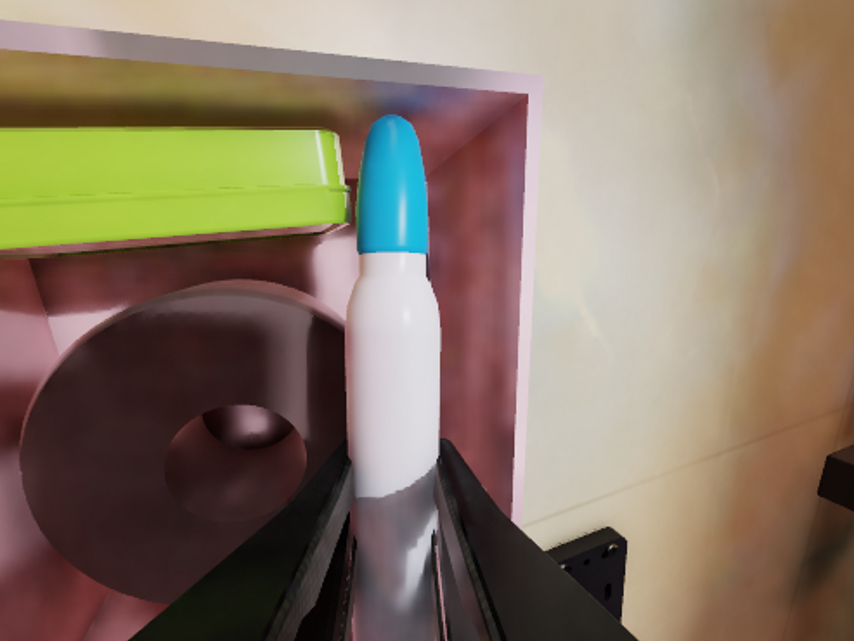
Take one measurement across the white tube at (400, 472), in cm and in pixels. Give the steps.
Real size ≈ 1.9 cm
Opposite edges: (351, 472), (434, 472)
Size in pixels = 434 - 351 = 83 px
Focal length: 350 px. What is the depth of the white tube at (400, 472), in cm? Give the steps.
Depth = focal length * real size / size in pixels = 350 * 1.9 / 83 = 8.0 cm
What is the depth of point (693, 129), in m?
0.189
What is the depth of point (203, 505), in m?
0.112
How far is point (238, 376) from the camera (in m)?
0.101
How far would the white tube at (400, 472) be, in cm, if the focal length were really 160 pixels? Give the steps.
Depth = focal length * real size / size in pixels = 160 * 1.9 / 83 = 3.7 cm
